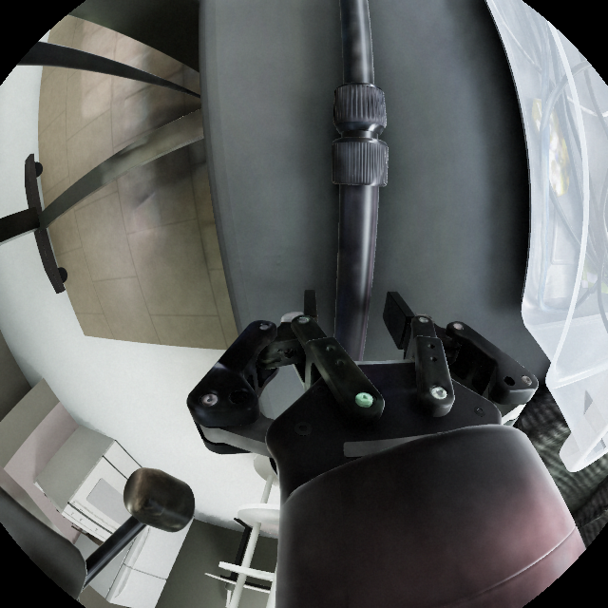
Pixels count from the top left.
Taking depth into account, point column 478, row 218 and the black rod at column 354, row 259 are 4.1 in apart.
The camera depth at the black rod at column 354, row 259 is 5.9 in.
The z-distance from the camera to point column 244, row 124 is 5.5 in.
In this image, the depth of point column 123, row 140 is roughly 21.7 in.
Looking through the camera, point column 344, row 292 is about 6.4 in away.
From where the picture was taken, point column 392, row 421 is about 2.8 in away.
